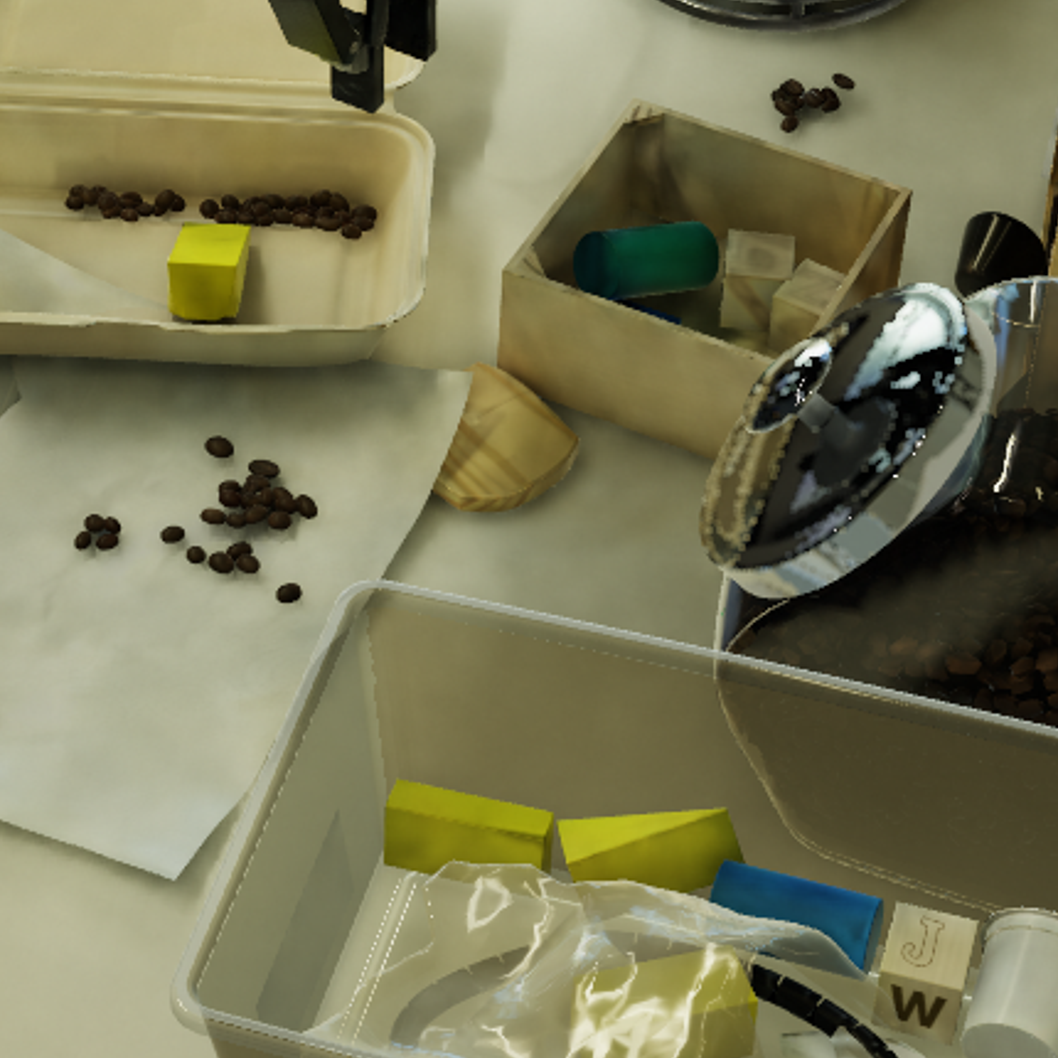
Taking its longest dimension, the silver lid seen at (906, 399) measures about 0.12m.
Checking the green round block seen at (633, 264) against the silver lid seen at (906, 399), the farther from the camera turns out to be the green round block.
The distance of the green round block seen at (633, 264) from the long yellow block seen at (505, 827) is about 0.30m.
